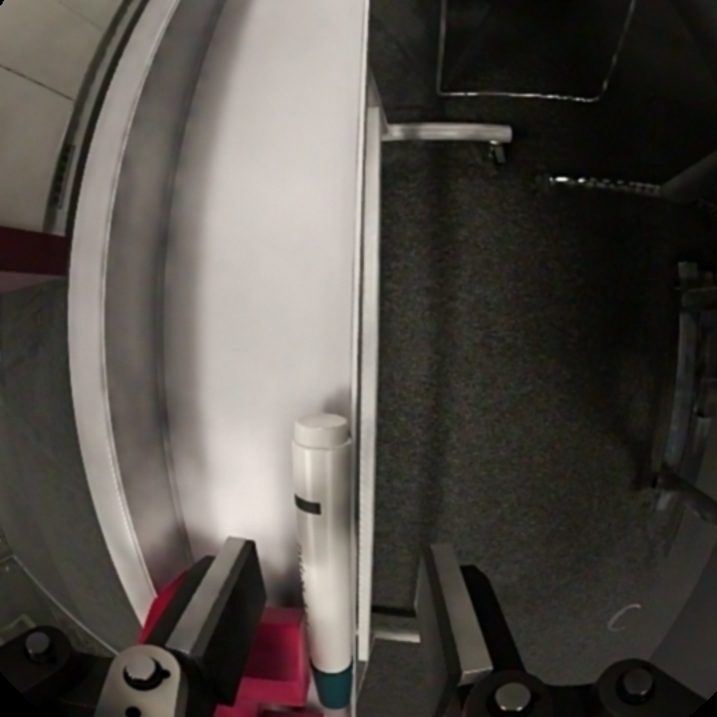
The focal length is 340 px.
The distance between the lens and the white marker located at [316, 441] is 8 cm.
The distance between the lens and the point at [643, 255] is 58 cm.
The distance between the lens and the point at [435, 199] is 69 cm.
